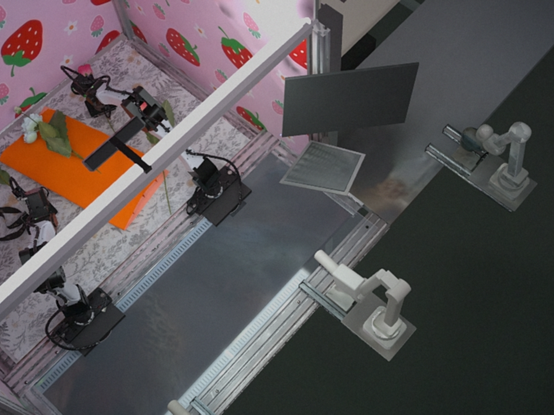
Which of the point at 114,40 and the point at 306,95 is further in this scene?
the point at 114,40

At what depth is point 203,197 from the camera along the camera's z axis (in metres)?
2.674

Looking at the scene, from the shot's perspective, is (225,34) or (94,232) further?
(225,34)

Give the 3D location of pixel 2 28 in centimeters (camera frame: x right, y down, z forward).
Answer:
(-92.2, -60.3, 258.6)

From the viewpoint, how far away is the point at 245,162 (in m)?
2.764

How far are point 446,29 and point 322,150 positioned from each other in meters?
1.007

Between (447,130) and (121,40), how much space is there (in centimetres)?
132.4

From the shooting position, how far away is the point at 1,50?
8.683 feet

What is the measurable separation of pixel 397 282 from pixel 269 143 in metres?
0.919

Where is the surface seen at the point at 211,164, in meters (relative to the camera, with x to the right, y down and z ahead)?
(-0.221, -0.146, 2.579)

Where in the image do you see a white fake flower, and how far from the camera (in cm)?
(60, 140), 277.6 cm

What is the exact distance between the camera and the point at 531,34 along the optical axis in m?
2.948

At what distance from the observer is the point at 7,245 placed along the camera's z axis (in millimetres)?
2662

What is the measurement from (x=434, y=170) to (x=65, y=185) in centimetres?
132.4

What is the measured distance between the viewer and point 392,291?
2050mm

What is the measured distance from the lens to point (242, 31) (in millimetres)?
2349

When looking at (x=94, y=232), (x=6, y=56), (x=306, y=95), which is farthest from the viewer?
(x=6, y=56)

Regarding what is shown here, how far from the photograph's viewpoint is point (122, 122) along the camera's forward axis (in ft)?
9.371
